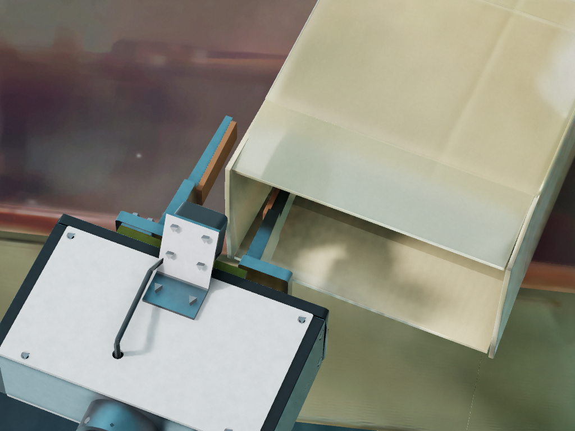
**I'd like the distance from the camera to the spot at pixel <509, 67>.
a. 99.2 centimetres
b. 66.5 centimetres**
a. 99.2 centimetres

**Estimate depth: the spot at pixel <400, 124>.
a. 203.1 centimetres
b. 97.1 centimetres**
b. 97.1 centimetres

**Which is the more distant of the spot at pixel <524, 321> and the spot at pixel <214, 338>?
a. the spot at pixel <524, 321>
b. the spot at pixel <214, 338>**
a. the spot at pixel <524, 321>

